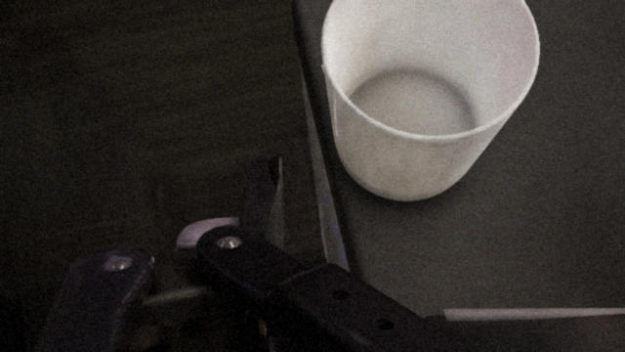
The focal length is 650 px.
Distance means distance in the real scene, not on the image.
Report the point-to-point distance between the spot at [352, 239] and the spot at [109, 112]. about 73.8 centimetres
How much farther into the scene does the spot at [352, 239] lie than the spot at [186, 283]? about 17.3 centimetres
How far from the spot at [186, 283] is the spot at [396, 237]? about 18.1 centimetres
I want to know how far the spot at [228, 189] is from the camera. about 90.4 centimetres
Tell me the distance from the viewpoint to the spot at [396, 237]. about 28.5 centimetres
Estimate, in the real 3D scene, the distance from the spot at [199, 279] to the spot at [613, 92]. about 25.5 centimetres
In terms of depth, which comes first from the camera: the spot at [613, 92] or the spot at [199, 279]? the spot at [199, 279]
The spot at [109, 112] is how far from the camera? about 94.5 centimetres
